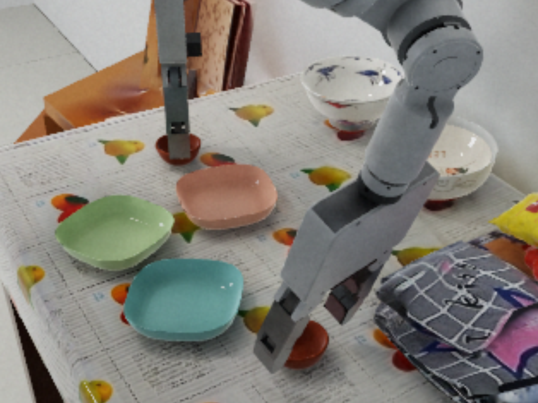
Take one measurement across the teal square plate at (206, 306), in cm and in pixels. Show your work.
Physical size ≈ 14.5 cm
Edges: (125, 300), (239, 300)
Size in pixels = 239 - 125 = 114 px
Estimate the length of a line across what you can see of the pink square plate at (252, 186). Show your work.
Physical size ≈ 14.4 cm
Edges: (181, 204), (275, 188)
Size in pixels = √((275 - 181)² + (204 - 188)²) = 95 px
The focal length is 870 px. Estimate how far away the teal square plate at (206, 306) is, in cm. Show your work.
Depth = focal length × physical size / size in pixels = 870 × 14.5 / 114 = 110.7 cm
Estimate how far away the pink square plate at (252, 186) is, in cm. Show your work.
Depth = focal length × physical size / size in pixels = 870 × 14.4 / 95 = 131.9 cm
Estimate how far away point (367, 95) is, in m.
1.59
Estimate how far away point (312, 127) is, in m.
1.54
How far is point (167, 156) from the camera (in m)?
1.39
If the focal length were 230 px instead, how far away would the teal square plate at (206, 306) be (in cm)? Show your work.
Depth = focal length × physical size / size in pixels = 230 × 14.5 / 114 = 29.3 cm
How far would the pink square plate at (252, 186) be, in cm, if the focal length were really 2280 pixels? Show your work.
Depth = focal length × physical size / size in pixels = 2280 × 14.4 / 95 = 345.6 cm
